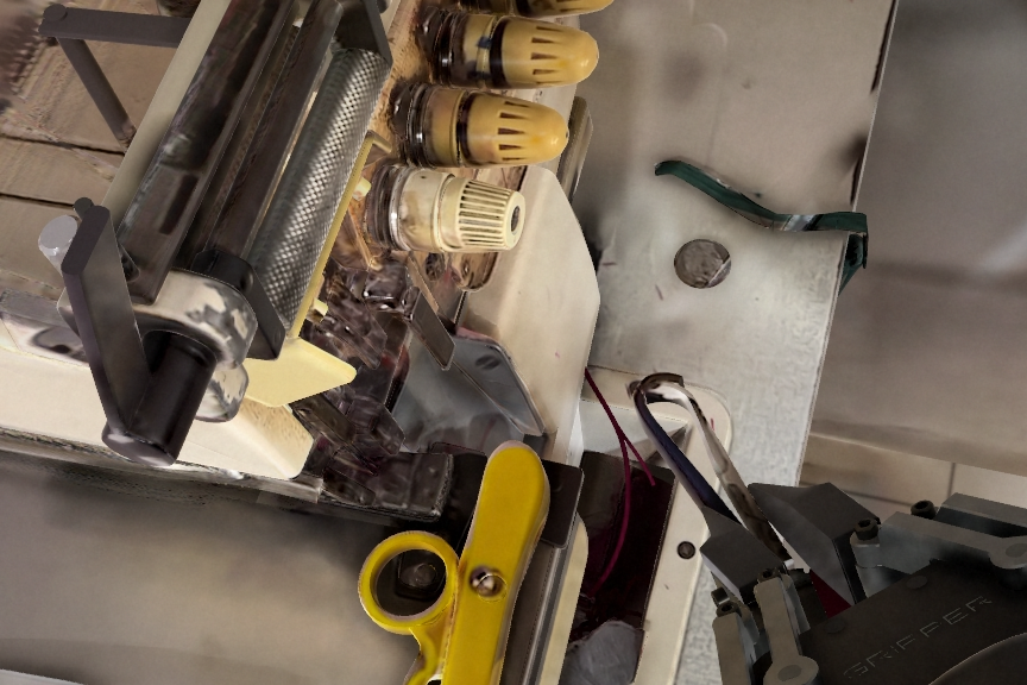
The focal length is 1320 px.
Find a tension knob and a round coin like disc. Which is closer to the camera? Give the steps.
Tension knob: at (534, 43), depth ≈ 35.6 cm
Round coin like disc: at (693, 258), depth ≈ 51.5 cm
Compare the depths: 35.6 < 51.5
Closer to the camera: tension knob
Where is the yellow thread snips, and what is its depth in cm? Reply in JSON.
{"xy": [465, 653], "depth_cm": 34.1}
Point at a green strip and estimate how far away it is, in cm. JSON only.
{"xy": [757, 215], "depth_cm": 52.3}
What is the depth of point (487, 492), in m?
0.36
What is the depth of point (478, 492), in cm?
37.9
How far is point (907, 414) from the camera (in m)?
1.17
